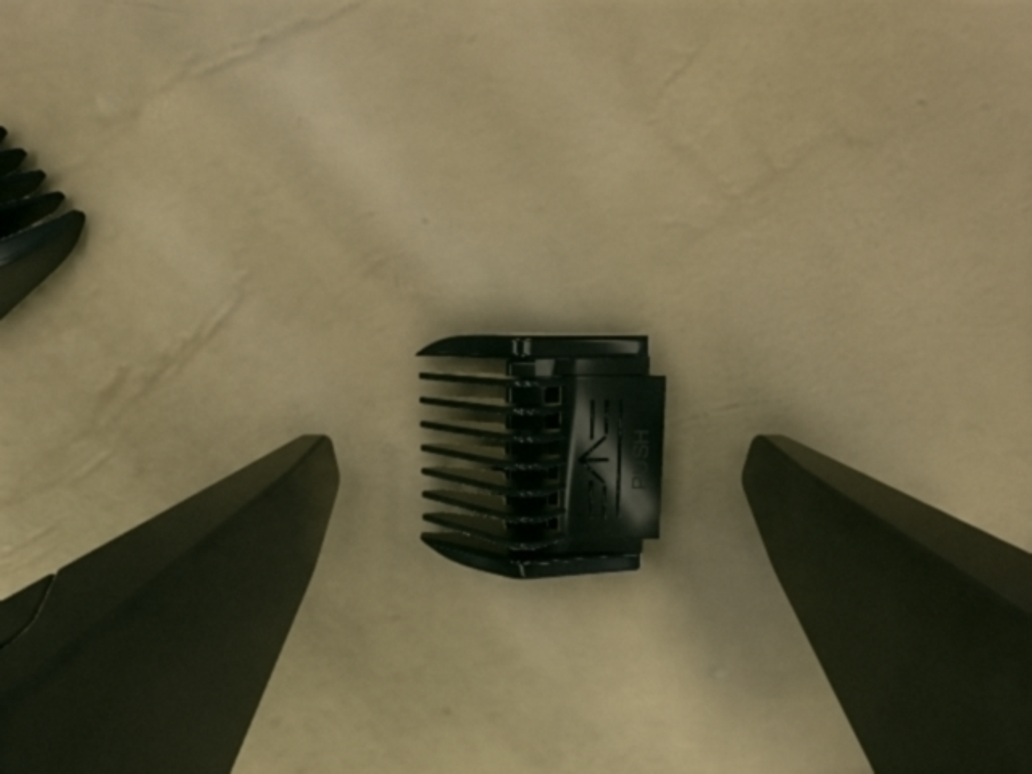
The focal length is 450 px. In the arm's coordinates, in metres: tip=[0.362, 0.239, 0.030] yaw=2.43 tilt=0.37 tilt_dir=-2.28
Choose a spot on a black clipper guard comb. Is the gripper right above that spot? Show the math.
Black clipper guard comb: pixel (602, 474)
Going straight down, the gripper lands at: (538, 447)
Offset right in the image ≈ 0.012 m
Offset up in the image ≈ -0.005 m
Image right, in the arm's axes = (cos(yaw), sin(yaw)) = (cos(2.43), sin(2.43)) = (-0.757, 0.653)
Image up, in the arm's axes = (-sin(yaw), cos(yaw)) = (-0.653, -0.757)
Move = offset right × image right + offset up × image up = 0.012 × (-0.757, 0.653) + (-0.005) × (-0.653, -0.757) = (-0.006, 0.012) m
New position = tip + move = (0.362, 0.239) + (-0.006, 0.012) = (0.356, 0.251) m
Distance to move = √((-0.006)² + 0.012²) = 0.013 m
Lined up (within 0.02 m)? 0.013 < 0.02, so yes
